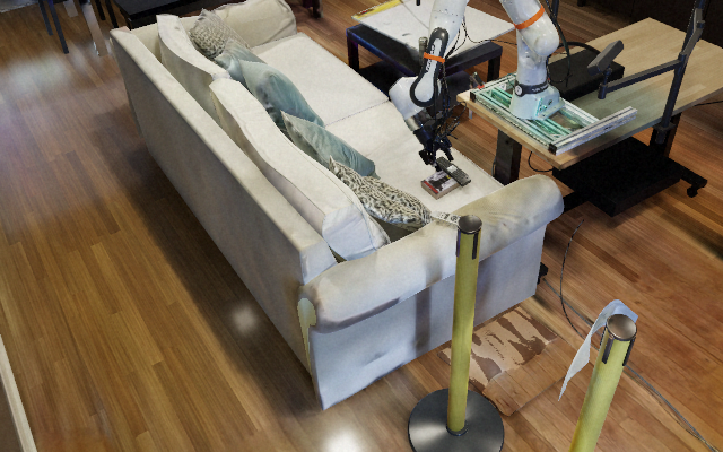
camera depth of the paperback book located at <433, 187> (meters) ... 2.69
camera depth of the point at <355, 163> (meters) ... 2.69
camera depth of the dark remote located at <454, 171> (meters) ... 2.71
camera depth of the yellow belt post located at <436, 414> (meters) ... 2.45
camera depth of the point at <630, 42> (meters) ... 3.03
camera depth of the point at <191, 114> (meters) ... 2.70
